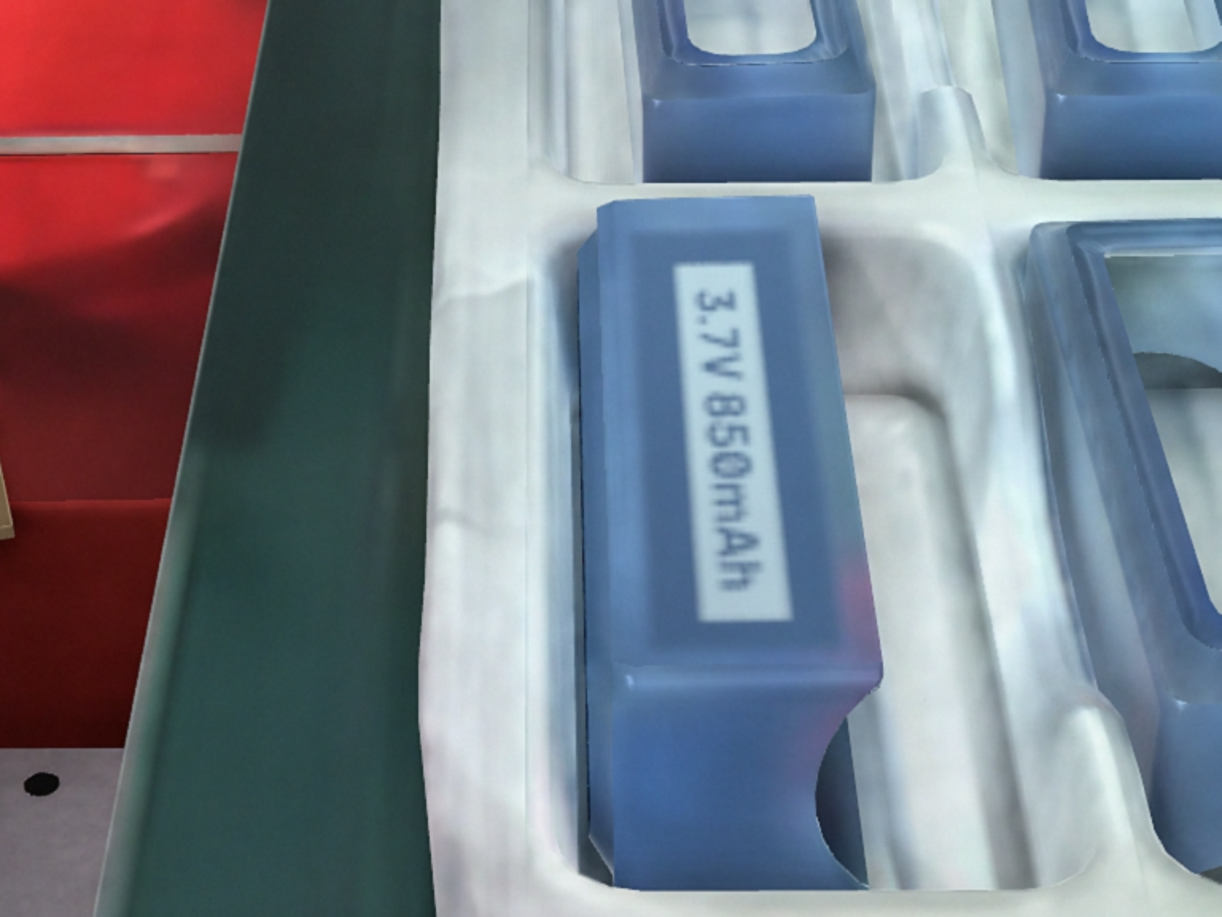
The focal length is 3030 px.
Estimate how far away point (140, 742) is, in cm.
29.2
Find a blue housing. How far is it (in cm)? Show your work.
Position in the image: (761, 612)
Endpoints: (582, 548), (865, 542)
Span in pixels = √((865 - 582)² + (548 - 542)²) = 283 px
True span ≈ 2.5 cm
Distance = focal length · true span / span in pixels = 3030 · 2.5 / 283 = 26.8 cm
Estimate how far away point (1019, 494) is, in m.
0.29
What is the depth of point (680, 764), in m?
0.25
